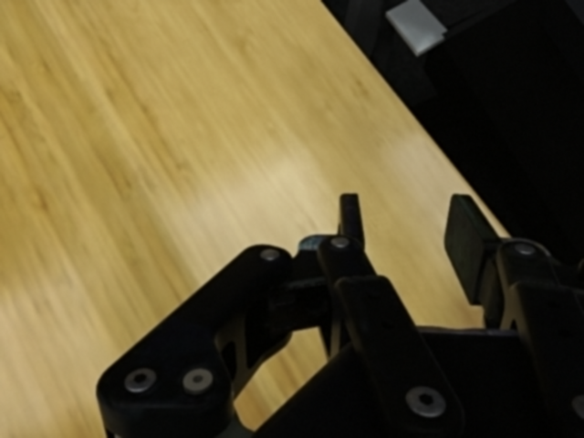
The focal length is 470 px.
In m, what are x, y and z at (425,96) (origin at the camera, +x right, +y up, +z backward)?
(0.294, 0.270, -1.025)

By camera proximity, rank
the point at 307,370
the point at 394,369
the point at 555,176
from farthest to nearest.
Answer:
the point at 555,176
the point at 307,370
the point at 394,369

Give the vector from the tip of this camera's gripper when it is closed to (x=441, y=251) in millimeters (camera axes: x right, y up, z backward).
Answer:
(39, -18, -77)

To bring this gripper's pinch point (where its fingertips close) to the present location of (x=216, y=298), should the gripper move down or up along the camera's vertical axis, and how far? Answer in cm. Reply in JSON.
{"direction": "down", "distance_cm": 1.8}

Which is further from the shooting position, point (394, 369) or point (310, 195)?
point (310, 195)

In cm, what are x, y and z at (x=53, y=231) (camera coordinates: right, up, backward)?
(-13.7, -0.7, -26.7)

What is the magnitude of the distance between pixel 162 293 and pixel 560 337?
20.7cm

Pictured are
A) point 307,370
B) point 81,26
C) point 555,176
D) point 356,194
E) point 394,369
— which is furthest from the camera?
point 555,176

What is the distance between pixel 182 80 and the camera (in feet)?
0.932

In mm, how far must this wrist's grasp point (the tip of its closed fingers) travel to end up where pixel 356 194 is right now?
21

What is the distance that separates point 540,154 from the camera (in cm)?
74.7

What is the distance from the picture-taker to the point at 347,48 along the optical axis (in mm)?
280

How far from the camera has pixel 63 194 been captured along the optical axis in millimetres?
272

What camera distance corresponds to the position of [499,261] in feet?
0.395

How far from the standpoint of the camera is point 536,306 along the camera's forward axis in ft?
0.306

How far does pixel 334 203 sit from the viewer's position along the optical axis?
25.7 centimetres

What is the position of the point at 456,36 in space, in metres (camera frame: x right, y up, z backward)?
(0.286, 0.317, -0.810)

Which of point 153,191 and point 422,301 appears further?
point 153,191

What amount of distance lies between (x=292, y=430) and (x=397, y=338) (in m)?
0.025

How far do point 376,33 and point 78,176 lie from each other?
0.961 ft

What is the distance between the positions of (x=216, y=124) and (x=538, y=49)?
73.2 cm

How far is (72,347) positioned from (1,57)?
0.192 m

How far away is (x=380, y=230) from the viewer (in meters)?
0.252

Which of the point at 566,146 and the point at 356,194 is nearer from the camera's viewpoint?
the point at 356,194

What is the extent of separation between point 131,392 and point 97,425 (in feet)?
0.628

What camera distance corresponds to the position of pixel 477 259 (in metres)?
0.134

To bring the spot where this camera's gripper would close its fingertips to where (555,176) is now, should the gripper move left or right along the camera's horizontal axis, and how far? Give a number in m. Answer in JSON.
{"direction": "right", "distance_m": 0.377}
